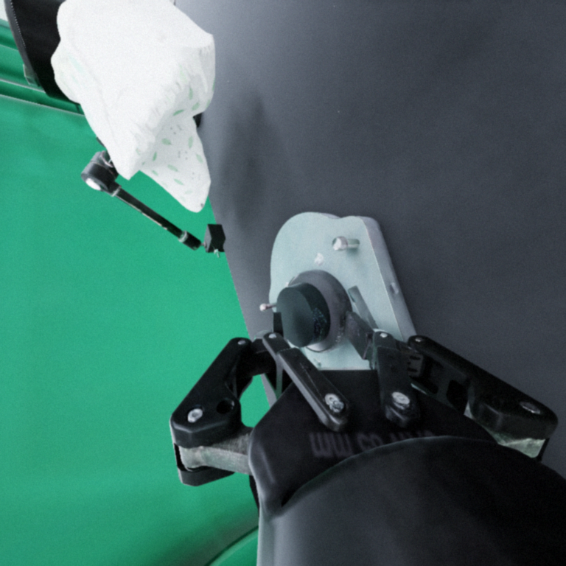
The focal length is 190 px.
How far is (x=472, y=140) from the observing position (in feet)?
0.383

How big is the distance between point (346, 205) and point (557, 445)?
0.680ft

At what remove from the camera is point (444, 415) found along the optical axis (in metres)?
0.071

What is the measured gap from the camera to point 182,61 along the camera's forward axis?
0.612 feet

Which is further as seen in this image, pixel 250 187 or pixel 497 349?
pixel 250 187

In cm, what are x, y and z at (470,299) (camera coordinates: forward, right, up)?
(12.7, 12.3, -1.1)

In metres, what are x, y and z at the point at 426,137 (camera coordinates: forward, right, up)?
(0.135, 0.100, 0.101)

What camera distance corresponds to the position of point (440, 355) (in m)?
0.102

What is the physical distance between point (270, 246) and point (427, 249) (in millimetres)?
225

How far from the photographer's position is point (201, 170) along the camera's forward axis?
1.082 feet

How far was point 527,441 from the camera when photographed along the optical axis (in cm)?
7.0

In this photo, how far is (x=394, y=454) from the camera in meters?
0.036

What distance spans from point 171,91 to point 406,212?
250mm

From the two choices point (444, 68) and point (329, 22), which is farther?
point (329, 22)

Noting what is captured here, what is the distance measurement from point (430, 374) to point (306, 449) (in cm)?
9.9

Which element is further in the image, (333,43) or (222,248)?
(222,248)

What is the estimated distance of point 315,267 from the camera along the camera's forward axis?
0.210m

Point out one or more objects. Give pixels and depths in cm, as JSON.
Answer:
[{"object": "round black disc", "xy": [323, 331], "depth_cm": 17.6}, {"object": "white cloth", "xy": [115, 63], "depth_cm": 17.4}]
